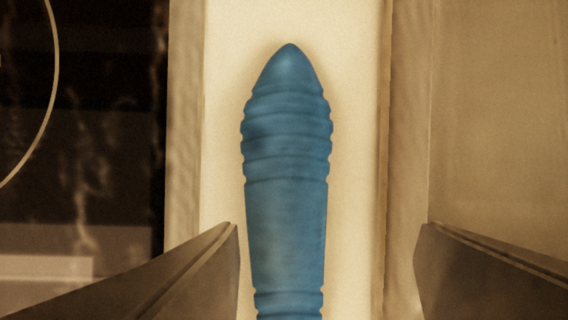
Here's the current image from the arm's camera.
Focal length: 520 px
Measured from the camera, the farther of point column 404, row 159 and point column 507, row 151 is point column 507, row 151.
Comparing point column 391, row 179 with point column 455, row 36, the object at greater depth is point column 455, row 36.
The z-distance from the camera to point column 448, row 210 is 21.0 cm.
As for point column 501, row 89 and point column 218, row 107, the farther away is point column 501, row 89.
